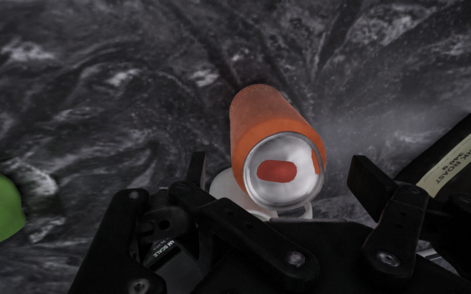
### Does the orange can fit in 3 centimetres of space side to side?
Nope

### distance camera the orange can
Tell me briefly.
I'd estimate 15.9 centimetres.

